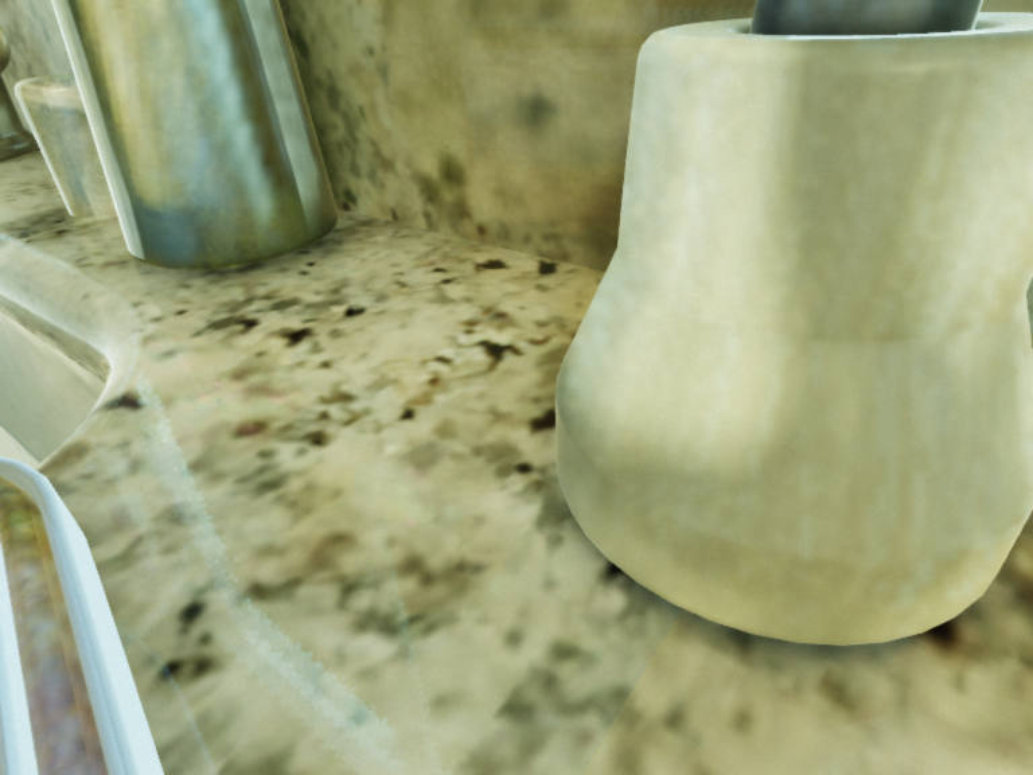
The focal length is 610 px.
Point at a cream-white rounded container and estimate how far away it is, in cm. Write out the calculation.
Position in the image: (794, 450)
Edge pixels: (794, 36), (794, 641)
Apparent span = 641 - 36 = 605 px
Physical span ≈ 6.9 cm
Distance = focal length × physical span / apparent span = 610 × 6.9 / 605 = 7.0 cm
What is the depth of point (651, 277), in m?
0.078
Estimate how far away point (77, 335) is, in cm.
19.5
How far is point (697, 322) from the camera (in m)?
0.073
